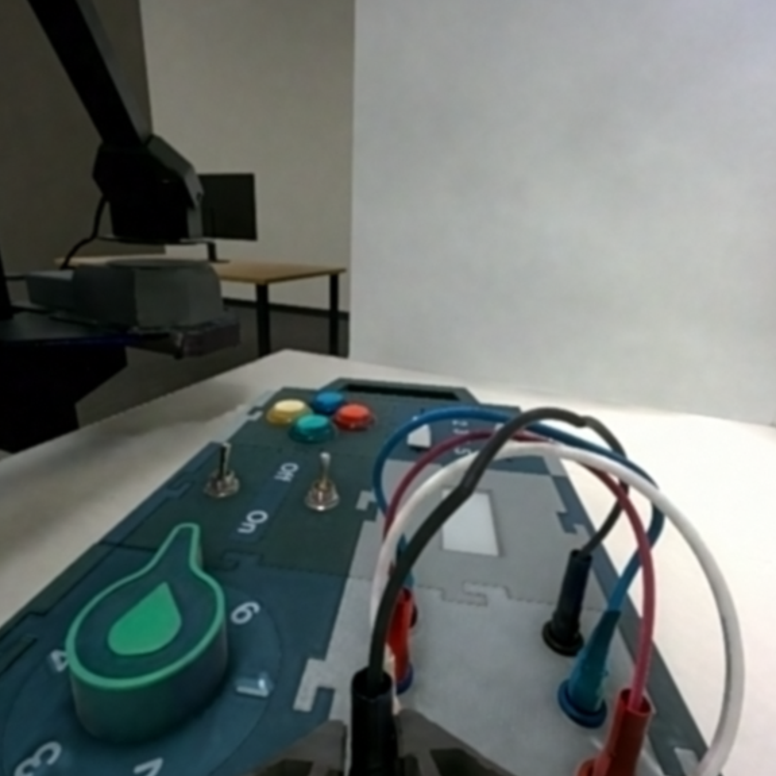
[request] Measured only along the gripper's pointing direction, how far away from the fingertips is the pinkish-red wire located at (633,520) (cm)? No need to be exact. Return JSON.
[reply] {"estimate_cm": 2}
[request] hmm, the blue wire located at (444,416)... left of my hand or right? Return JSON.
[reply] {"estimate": "right"}
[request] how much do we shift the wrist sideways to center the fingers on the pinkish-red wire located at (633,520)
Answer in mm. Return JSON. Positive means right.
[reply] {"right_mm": 62}
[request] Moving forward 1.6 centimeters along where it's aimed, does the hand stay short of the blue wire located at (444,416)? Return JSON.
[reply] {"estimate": true}
